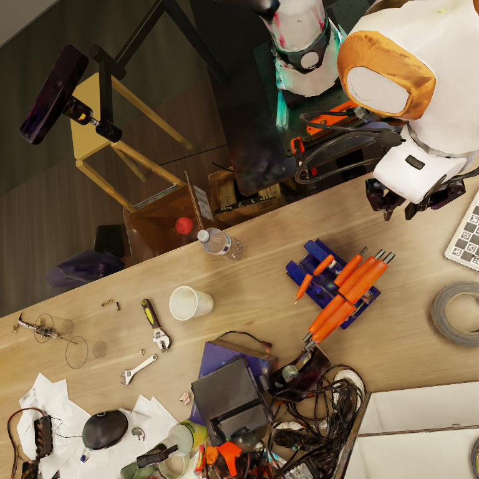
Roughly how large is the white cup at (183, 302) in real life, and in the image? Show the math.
True size ≈ 12.2 cm
Edge pixels: (169, 307), (210, 295)
Size in the image = √((210 − 169)² + (307 − 295)²) = 43 px
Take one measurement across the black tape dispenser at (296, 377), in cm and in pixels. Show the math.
True size ≈ 14.7 cm
Edge pixels: (277, 397), (322, 351)
Size in the image = √((322 − 277)² + (397 − 351)²) = 64 px
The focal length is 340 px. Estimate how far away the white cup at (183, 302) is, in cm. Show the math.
Distance = focal length × true size ÷ size in the image = 340 × 12.2 ÷ 43 = 96.5 cm
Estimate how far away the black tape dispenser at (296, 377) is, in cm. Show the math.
Distance = focal length × true size ÷ size in the image = 340 × 14.7 ÷ 64 = 78.1 cm
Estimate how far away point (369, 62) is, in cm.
32.6
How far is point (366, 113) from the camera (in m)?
0.456
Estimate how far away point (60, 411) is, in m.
1.126
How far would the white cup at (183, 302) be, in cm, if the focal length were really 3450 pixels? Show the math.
Distance = focal length × true size ÷ size in the image = 3450 × 12.2 ÷ 43 = 978.8 cm
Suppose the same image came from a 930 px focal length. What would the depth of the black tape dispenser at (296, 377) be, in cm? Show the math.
Distance = focal length × true size ÷ size in the image = 930 × 14.7 ÷ 64 = 213.6 cm
